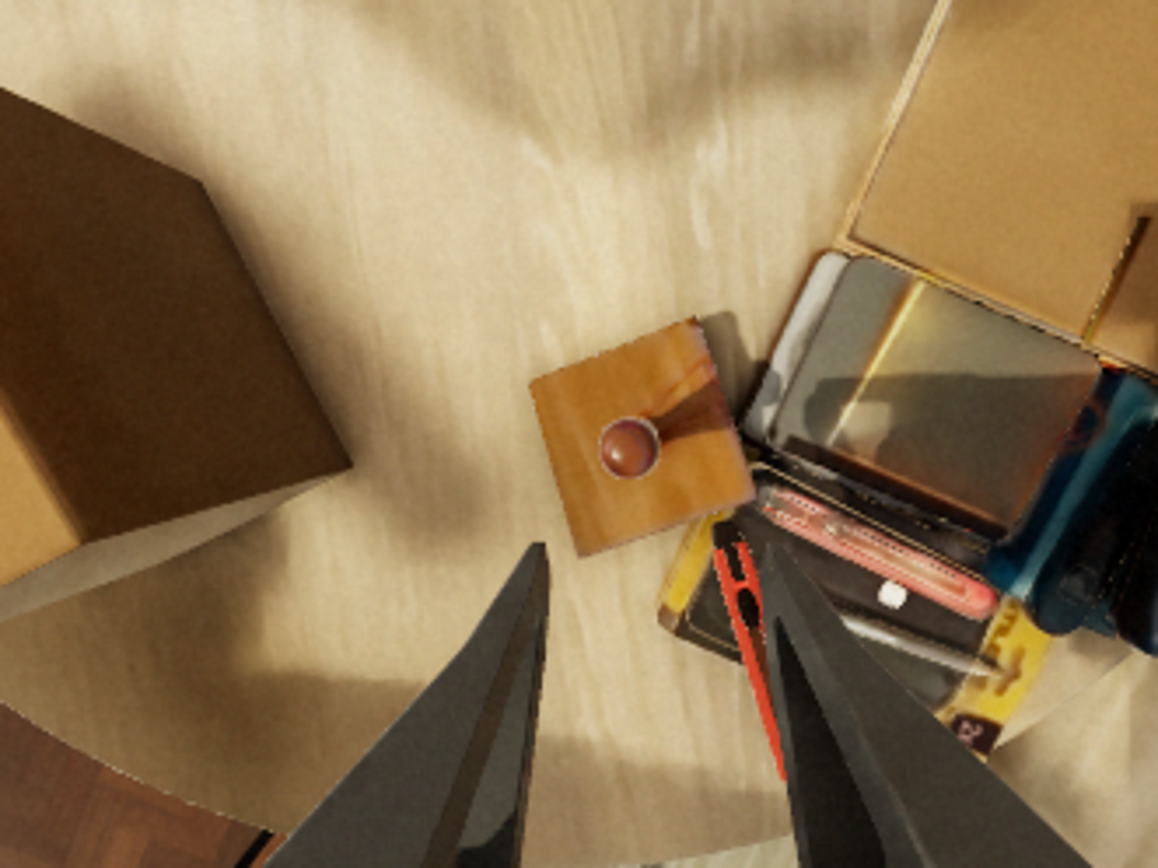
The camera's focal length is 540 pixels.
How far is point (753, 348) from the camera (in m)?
0.253
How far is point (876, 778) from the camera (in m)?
0.069
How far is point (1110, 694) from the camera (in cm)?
29.9
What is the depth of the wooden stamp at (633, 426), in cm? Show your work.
Physical size ~ 8.2 cm
Endpoints: (608, 350), (668, 528)
Apparent size = sqrt((668 - 608)**2 + (528 - 350)**2) = 188 px
Distance from the camera = focal length * physical size / apparent size = 540 * 8.2 / 188 = 23.6 cm
